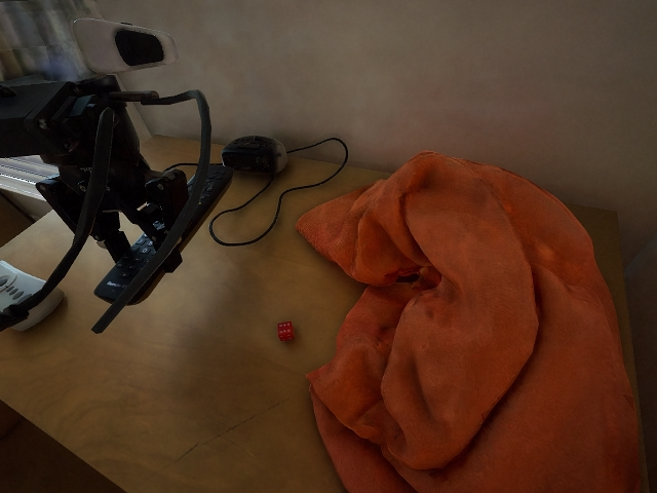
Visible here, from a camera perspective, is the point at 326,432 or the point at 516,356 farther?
the point at 326,432

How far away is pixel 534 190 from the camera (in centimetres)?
30.2

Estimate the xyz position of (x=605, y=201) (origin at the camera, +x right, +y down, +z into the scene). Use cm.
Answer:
(37.1, -6.0, 44.8)

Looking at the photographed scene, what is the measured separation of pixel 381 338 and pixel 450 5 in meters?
0.360

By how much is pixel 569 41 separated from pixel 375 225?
280mm

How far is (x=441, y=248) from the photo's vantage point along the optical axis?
0.255 metres

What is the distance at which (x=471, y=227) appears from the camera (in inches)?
9.66

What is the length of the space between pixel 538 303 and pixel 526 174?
304 mm

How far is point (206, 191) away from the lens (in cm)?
40.5

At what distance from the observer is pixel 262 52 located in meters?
0.495

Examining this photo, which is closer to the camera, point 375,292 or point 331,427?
point 331,427

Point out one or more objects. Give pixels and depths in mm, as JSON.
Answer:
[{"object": "orange towel", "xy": [396, 411], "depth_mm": 234}]

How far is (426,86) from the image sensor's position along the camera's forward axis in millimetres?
435

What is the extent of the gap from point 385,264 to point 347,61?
29.6cm

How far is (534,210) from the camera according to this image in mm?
296

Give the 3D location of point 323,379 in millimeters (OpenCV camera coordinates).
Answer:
(-4, 110, 277)

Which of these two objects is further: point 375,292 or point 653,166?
point 653,166

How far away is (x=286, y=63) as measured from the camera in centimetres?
49.1
